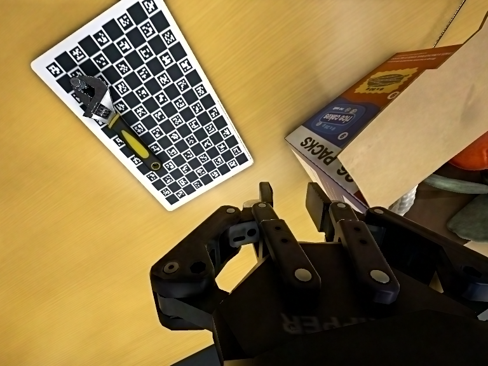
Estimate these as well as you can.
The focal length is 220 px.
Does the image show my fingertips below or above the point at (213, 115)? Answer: The fingertips appear below the point at (213, 115) in the image.
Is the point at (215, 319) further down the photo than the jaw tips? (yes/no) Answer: Yes.
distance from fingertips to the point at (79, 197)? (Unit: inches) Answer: Approximately 17.0 in.
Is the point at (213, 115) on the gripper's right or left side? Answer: Left, I think.
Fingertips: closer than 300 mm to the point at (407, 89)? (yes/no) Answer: Yes.
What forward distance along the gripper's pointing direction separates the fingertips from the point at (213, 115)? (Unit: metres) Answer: Roughly 0.228 m.
